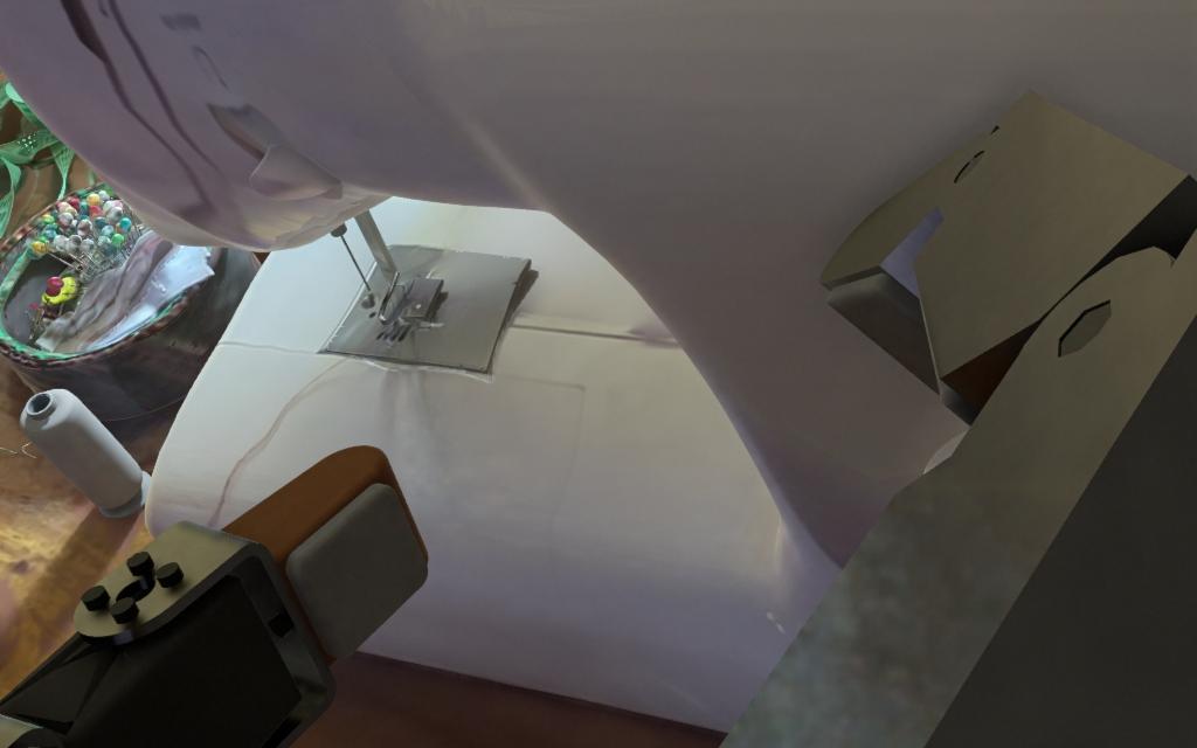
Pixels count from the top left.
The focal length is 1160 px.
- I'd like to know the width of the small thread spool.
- ~24 millimeters
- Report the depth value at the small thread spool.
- ~453 millimeters
